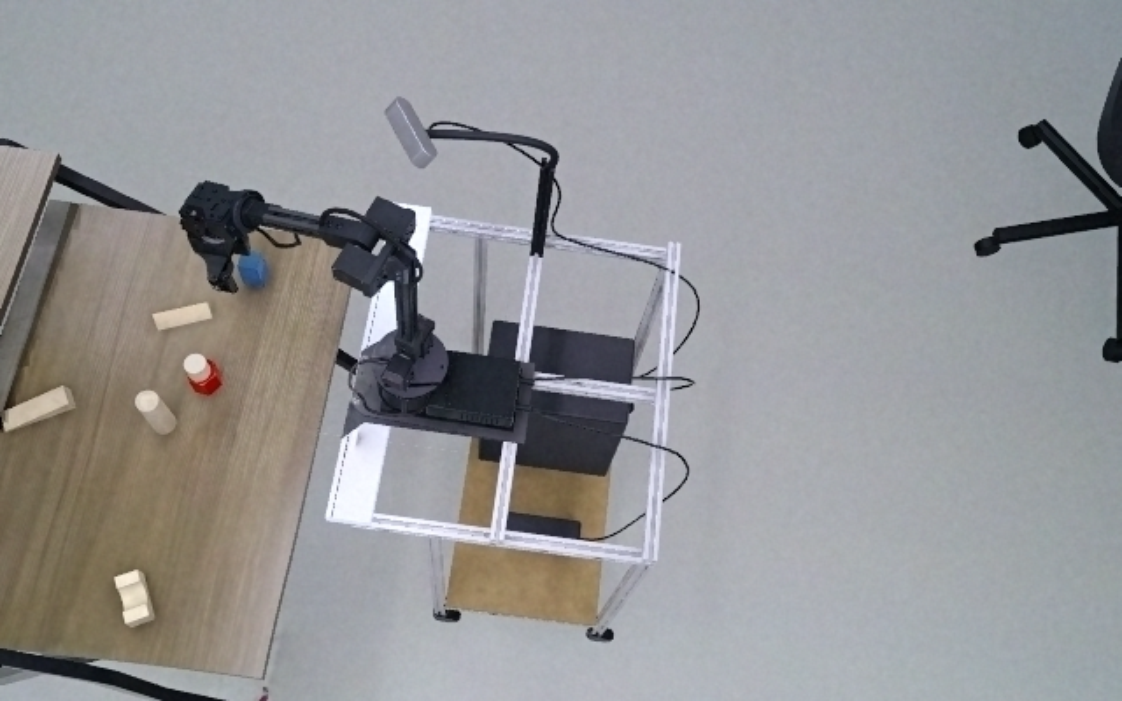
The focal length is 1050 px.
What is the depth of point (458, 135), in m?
1.291
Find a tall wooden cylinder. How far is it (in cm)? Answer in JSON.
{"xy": [149, 400], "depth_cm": 134.8}
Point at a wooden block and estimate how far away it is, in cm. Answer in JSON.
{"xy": [60, 402], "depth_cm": 141.1}
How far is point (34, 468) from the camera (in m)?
1.390
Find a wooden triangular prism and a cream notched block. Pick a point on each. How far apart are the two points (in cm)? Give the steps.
Wooden triangular prism: at (191, 312), depth ≈ 148.4 cm
Cream notched block: at (137, 586), depth ≈ 132.1 cm
Difference in the image plane ≈ 34.9 cm
Depth difference = 148.4 - 132.1 = 16.3 cm
Distance = √(difference in the image plane² + depth difference²) = √(34.9² + 16.3²) = 38.5 cm
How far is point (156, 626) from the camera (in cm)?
132.2
